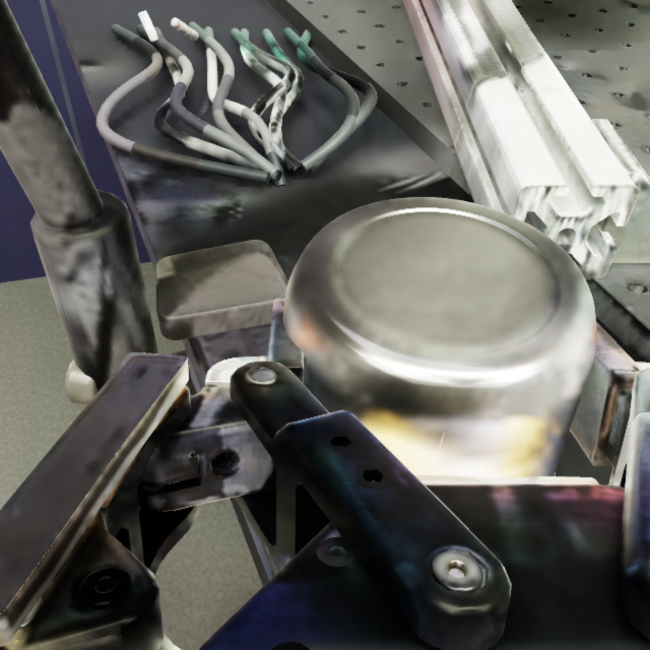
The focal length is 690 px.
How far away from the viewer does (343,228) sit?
6.09 inches

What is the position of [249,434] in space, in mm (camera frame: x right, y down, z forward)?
(-13, 19, 120)

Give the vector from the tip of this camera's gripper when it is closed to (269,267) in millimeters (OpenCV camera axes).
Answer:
(-45, -22, 77)

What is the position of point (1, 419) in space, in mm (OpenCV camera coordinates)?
(-590, 173, 1251)

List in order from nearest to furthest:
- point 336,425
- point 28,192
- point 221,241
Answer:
point 336,425, point 28,192, point 221,241

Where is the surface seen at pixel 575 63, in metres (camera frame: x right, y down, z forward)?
(0.142, -0.148, 0.389)

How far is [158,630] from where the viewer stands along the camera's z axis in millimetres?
79

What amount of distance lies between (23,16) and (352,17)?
99.2 cm

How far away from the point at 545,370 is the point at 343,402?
0.126ft

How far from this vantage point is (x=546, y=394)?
12.9cm

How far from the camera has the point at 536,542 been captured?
0.089m

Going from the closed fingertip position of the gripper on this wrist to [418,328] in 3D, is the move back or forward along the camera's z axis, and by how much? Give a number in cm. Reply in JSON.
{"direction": "back", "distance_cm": 4.2}

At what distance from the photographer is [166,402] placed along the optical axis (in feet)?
0.363

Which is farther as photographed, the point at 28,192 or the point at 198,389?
the point at 198,389

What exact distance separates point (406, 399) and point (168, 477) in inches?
1.75

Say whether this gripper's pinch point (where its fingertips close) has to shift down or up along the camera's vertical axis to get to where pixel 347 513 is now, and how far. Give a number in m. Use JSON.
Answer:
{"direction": "down", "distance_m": 0.022}

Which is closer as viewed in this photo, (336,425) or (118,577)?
(118,577)

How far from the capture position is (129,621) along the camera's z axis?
0.242 ft

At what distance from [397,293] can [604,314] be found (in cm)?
14.0

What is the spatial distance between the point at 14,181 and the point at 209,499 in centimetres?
143.3

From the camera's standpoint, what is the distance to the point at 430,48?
36.3 cm

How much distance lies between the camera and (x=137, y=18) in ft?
1.474

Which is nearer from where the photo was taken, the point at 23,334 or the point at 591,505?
the point at 591,505

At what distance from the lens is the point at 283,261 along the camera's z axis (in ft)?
0.892

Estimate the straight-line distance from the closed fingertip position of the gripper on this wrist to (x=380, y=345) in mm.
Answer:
49

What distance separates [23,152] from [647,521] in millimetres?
175

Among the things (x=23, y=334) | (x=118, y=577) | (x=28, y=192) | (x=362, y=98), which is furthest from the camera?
(x=23, y=334)
